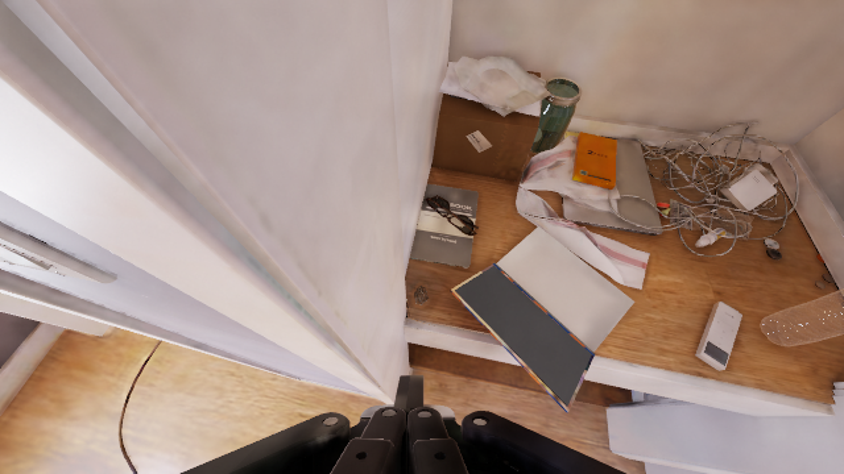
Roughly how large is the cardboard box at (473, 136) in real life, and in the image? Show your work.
Real span: about 21.3 cm
Edge pixels: (436, 129), (531, 148)
Span in the image = sqrt((531 - 436)^2 + (148 - 129)^2) = 97 px
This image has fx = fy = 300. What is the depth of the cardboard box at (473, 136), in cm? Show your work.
Distance = focal length * real span / span in the image = 300 * 21.3 / 97 = 65.9 cm
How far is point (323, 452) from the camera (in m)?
0.093
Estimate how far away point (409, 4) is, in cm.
30.2
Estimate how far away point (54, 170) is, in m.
0.066
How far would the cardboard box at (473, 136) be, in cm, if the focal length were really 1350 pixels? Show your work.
Distance = focal length * real span / span in the image = 1350 * 21.3 / 97 = 296.4 cm
